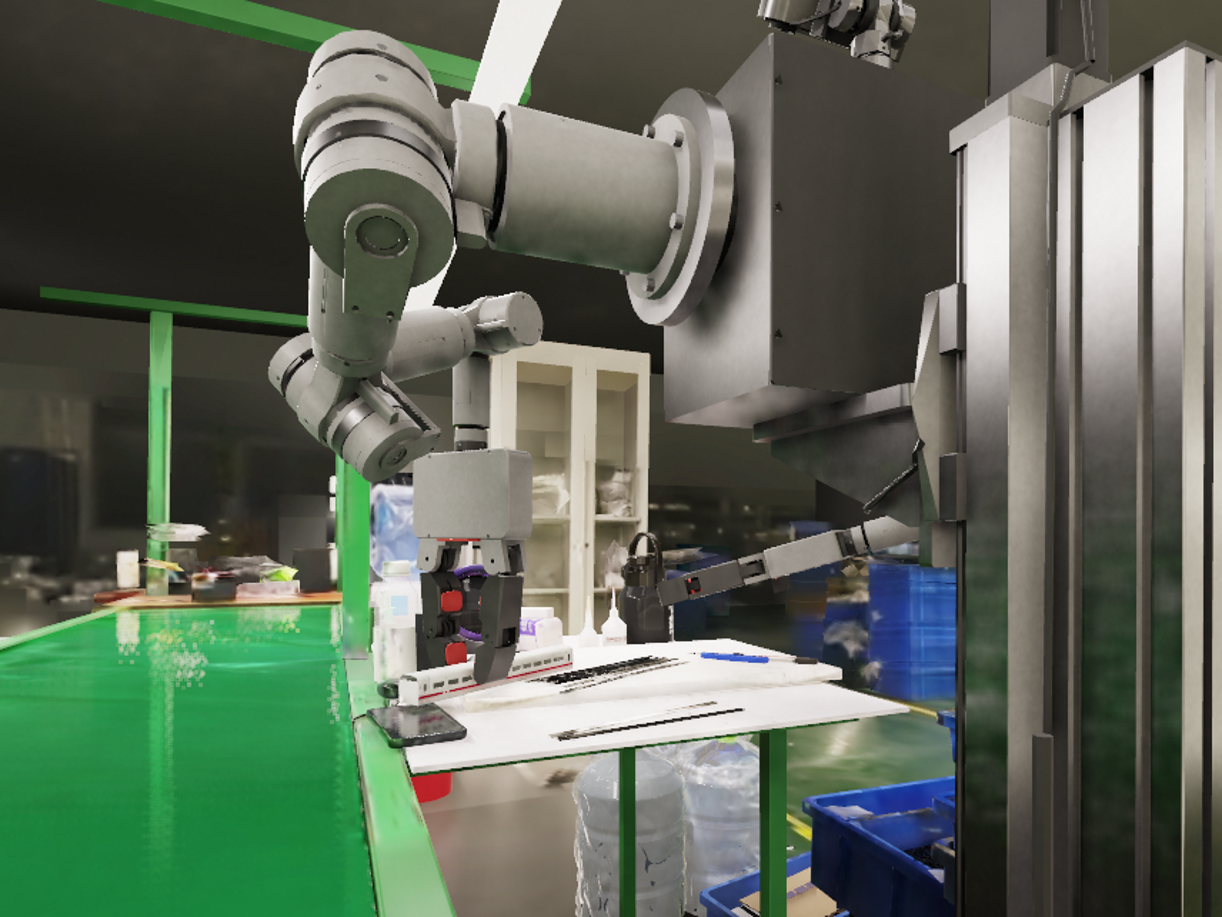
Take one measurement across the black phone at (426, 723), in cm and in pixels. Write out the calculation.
Physical size ≈ 8.5 cm
Opposite edges: (375, 729), (456, 720)
Size in pixels = √((456 − 375)² + (729 − 720)²) = 81 px
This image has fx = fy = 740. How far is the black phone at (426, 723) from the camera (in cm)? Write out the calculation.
Distance = focal length × physical size / size in pixels = 740 × 8.5 / 81 = 77.7 cm
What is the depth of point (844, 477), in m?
0.582
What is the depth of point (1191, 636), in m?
0.377
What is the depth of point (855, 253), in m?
0.533
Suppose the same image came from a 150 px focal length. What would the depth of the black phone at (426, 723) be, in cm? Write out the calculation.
Distance = focal length × physical size / size in pixels = 150 × 8.5 / 81 = 15.7 cm
